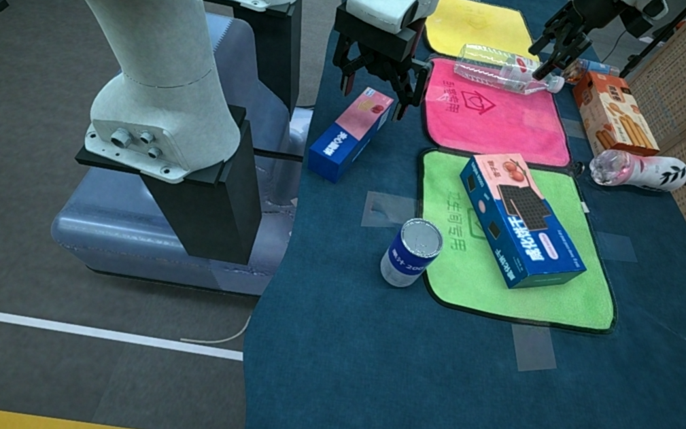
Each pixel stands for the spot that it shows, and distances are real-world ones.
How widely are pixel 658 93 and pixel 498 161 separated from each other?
133.3 cm

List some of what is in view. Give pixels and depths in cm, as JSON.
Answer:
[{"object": "water bottle", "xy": [514, 76], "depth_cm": 68.9}, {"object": "green cloth", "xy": [457, 269], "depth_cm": 48.4}, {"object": "drink can", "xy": [401, 264], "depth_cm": 40.0}]

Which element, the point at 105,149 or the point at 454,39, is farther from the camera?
the point at 454,39

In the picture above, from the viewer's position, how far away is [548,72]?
64.3 centimetres

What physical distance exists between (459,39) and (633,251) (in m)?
0.598

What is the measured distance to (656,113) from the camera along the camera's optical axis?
1.300 m

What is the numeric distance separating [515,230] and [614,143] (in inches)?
13.58

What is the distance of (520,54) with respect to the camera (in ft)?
2.707

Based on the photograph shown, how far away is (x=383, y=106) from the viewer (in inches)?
22.74

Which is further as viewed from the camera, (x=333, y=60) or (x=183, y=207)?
(x=183, y=207)

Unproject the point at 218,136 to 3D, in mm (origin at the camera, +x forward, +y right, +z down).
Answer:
(490, -185, -115)

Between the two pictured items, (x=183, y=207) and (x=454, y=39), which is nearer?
(x=183, y=207)

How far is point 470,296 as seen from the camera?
1.525 ft

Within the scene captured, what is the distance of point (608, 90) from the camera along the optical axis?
701mm

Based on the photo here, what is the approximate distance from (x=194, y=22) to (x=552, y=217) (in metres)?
0.538

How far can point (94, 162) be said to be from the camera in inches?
19.02

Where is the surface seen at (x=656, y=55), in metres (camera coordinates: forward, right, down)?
(1.379, 1.311, -0.666)

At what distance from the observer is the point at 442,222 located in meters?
0.524
